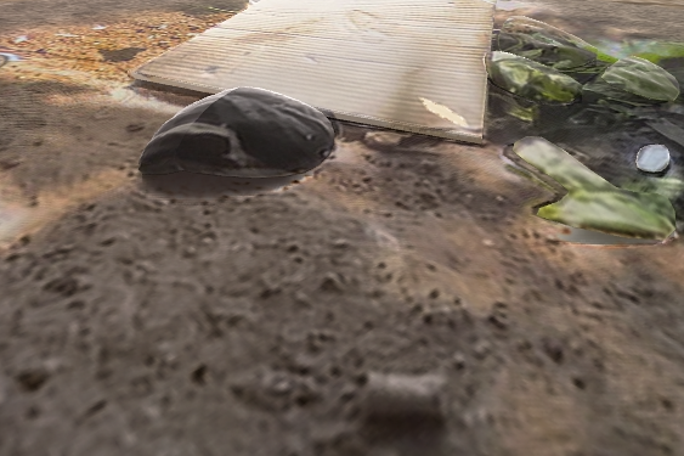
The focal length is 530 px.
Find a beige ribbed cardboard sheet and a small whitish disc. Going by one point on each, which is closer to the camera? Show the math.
Beige ribbed cardboard sheet: pixel (362, 72), depth ≈ 47.2 cm
Small whitish disc: pixel (651, 159), depth ≈ 32.4 cm
Compare the depths: 32.4 < 47.2
Answer: small whitish disc
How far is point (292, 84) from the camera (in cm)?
43.1
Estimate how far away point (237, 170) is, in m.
0.275
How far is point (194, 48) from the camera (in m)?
0.533
